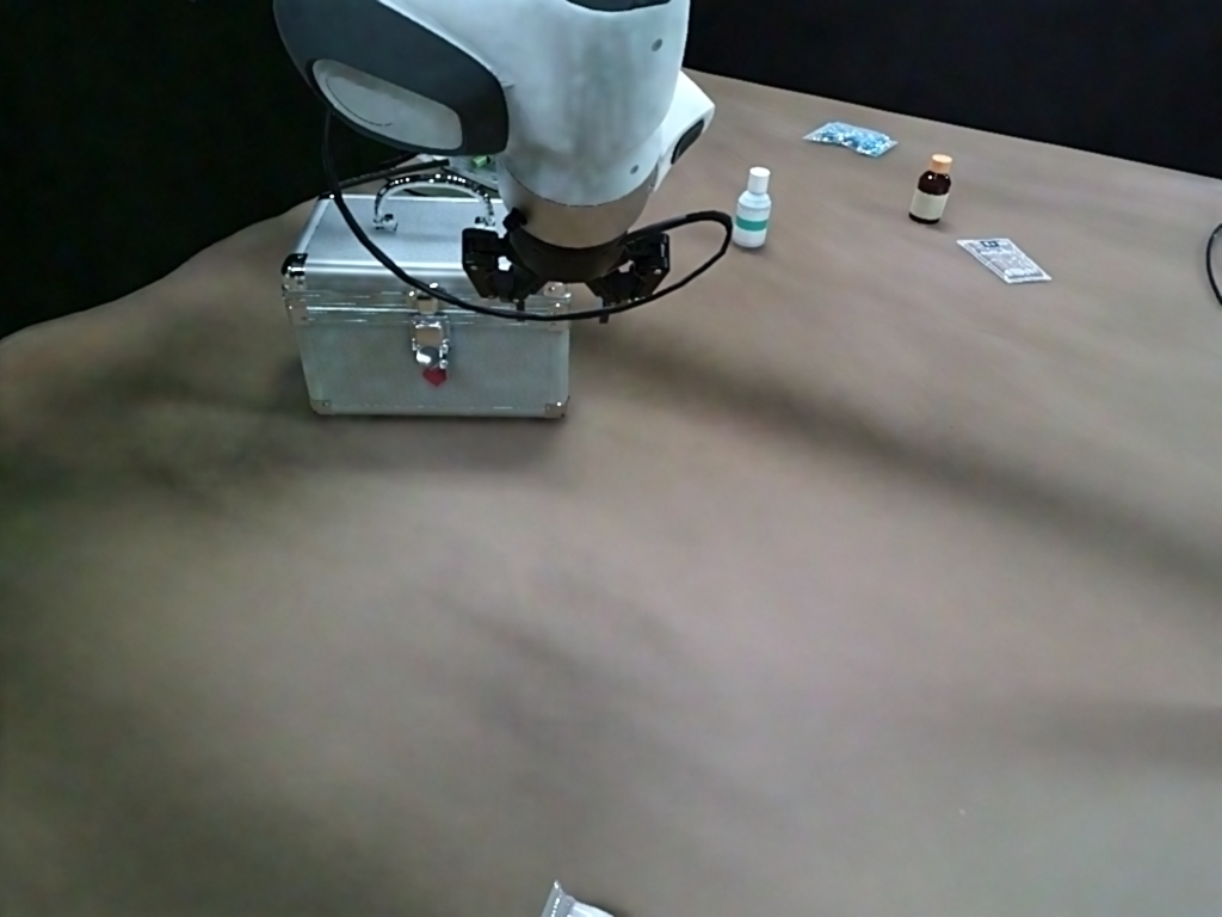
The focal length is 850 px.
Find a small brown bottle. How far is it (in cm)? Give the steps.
Location: (930, 183)
Endpoints: (922, 224), (937, 173)
Span in pixels = √((937 − 922)² + (224 − 173)²) = 53 px
Actual span ≈ 7.1 cm
Distance from the camera = focal length × actual span / span in pixels = 850 × 7.1 / 53 = 113.9 cm
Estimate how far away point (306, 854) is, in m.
0.503
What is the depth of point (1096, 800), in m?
0.555
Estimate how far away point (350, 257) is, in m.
0.729
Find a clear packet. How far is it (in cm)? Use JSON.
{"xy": [1003, 262], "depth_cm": 112.3}
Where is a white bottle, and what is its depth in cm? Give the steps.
Location: (748, 219)
Endpoints: (747, 246), (756, 193)
Span in pixels = √((756 − 747)² + (246 − 193)²) = 54 px
Actual span ≈ 7.0 cm
Distance from the camera = focal length × actual span / span in pixels = 850 × 7.0 / 54 = 110.2 cm
